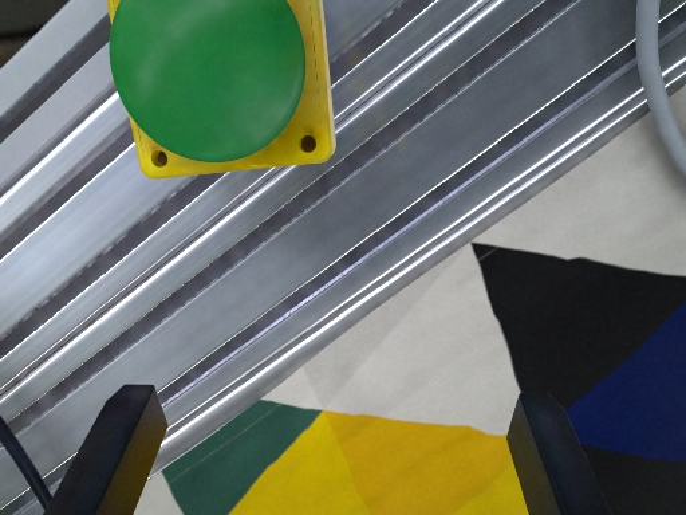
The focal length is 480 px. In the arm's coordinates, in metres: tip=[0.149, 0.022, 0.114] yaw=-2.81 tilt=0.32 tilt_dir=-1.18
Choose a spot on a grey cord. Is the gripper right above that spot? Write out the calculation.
Grey cord: at (651, 82)
Spot straight below the gripper: (343, 252)
Gap right in the picture ≈ 0.135 m
Gap up in the picture ≈ 0.084 m
Picture right, in the arm's axes = (cos(yaw), sin(yaw)) = (cos(-2.81), sin(-2.81)) = (-0.946, -0.326)
Picture up, in the arm's axes = (-sin(yaw), cos(yaw)) = (0.326, -0.946)
Move = gap right · picture right + gap up · picture up = 0.135 · (-0.946, -0.326) + 0.084 · (0.326, -0.946) = (-0.100, -0.123) m
Target = tip + move = (0.149, 0.022) + (-0.100, -0.123) = (0.049, -0.101) m
Distance to move = √((-0.100)² + (-0.123)²) = 0.159 m
Lined up (within 0.02 m)? 0.159 ≥ 0.02, so no
